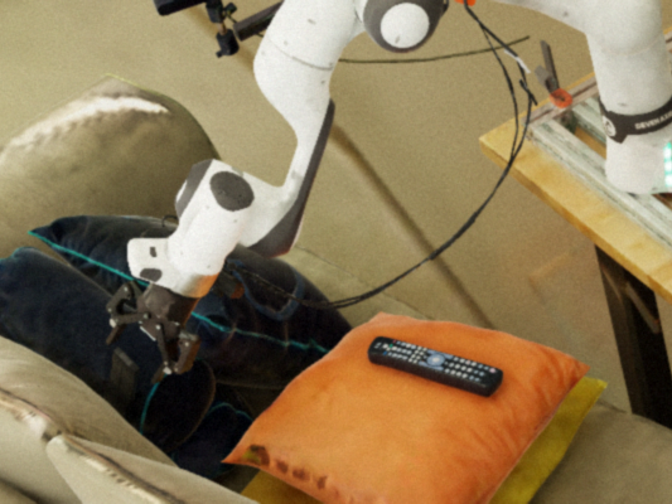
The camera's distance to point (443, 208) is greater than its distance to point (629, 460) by 1.30 metres.
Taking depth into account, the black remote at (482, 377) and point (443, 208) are 1.46 metres apart.
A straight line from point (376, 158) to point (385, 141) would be 0.05 metres long.
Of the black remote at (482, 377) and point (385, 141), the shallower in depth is the black remote at (482, 377).
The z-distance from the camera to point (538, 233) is 5.75 metres.
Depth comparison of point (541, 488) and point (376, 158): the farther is point (376, 158).
